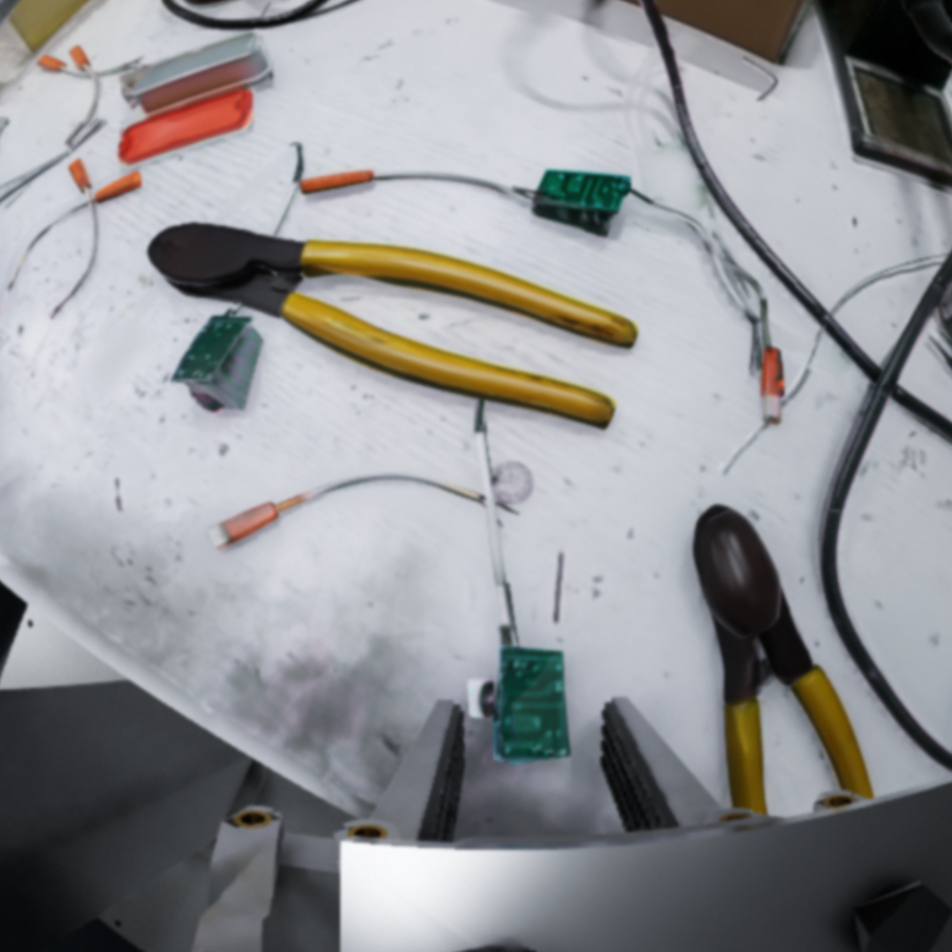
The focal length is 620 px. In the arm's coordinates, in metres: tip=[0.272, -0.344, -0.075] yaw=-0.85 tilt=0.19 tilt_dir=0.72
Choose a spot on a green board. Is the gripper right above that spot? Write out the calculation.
Green board: pixel (535, 695)
Where the gripper would land: (532, 733)
Offset right in the picture ≈ 0.001 m
Offset up in the picture ≈ 0.011 m
Picture right, in the arm's axes = (cos(yaw), sin(yaw)) = (cos(-0.85), sin(-0.85)) = (0.660, -0.751)
Picture up, in the arm's axes = (-sin(yaw), cos(yaw)) = (0.751, 0.660)
Move = offset right × picture right + offset up × picture up = 0.001 × (0.660, -0.751) + 0.011 × (0.751, 0.660) = (0.009, 0.007) m
Target = tip + move = (0.272, -0.344) + (0.009, 0.007) = (0.281, -0.337) m
Length of the move = √(0.009² + 0.007²) = 0.011 m
Lined up (within 0.02 m)? 0.011 < 0.02, so yes
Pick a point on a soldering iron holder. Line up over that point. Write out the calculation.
Soldering iron holder: pixel (862, 22)
Where the gripper would land: (532, 733)
Offset right in the picture ≈ 0.178 m
Offset up in the picture ≈ 0.308 m
Picture right, in the arm's axes = (cos(yaw), sin(yaw)) = (cos(-0.85), sin(-0.85)) = (0.660, -0.751)
Picture up, in the arm's axes = (-sin(yaw), cos(yaw)) = (0.751, 0.660)
Move = offset right × picture right + offset up × picture up = 0.178 × (0.660, -0.751) + 0.308 × (0.751, 0.660) = (0.349, 0.070) m
Target = tip + move = (0.272, -0.344) + (0.349, 0.070) = (0.621, -0.274) m
Length of the move = √(0.349² + 0.070²) = 0.356 m
Already lined up (within 0.02 m)? 0.356 ≥ 0.02, so no
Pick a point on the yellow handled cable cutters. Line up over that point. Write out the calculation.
Yellow handled cable cutters: pixel (217, 267)
Where the gripper would land: (532, 733)
Offset right in the picture ≈ -0.116 m
Offset up in the picture ≈ 0.155 m
Picture right, in the arm's axes = (cos(yaw), sin(yaw)) = (cos(-0.85), sin(-0.85)) = (0.660, -0.751)
Picture up, in the arm's axes = (-sin(yaw), cos(yaw)) = (0.751, 0.660)
Move = offset right × picture right + offset up × picture up = -0.116 × (0.660, -0.751) + 0.155 × (0.751, 0.660) = (0.040, 0.189) m
Target = tip + move = (0.272, -0.344) + (0.040, 0.189) = (0.312, -0.155) m
Length of the move = √(0.040² + 0.189²) = 0.193 m
Already lined up (within 0.02 m)? 0.193 ≥ 0.02, so no
